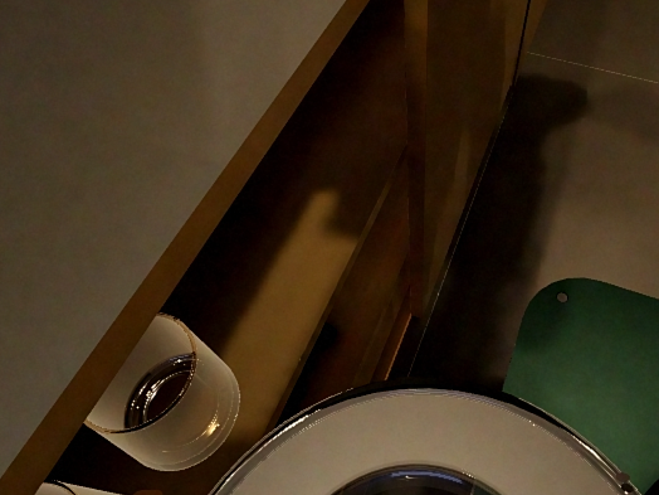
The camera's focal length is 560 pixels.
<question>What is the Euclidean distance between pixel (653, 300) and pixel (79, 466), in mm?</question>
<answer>Around 532 mm, point to point.</answer>
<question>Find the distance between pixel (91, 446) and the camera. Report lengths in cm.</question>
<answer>I'd say 42.9 cm.</answer>
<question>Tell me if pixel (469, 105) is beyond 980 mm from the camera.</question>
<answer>no</answer>
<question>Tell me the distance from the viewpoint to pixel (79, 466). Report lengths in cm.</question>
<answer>42.3 cm, roughly.</answer>
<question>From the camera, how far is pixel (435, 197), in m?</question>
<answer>0.613 m from the camera.</answer>
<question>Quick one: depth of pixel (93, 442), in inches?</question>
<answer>Maybe 16.9 in.</answer>
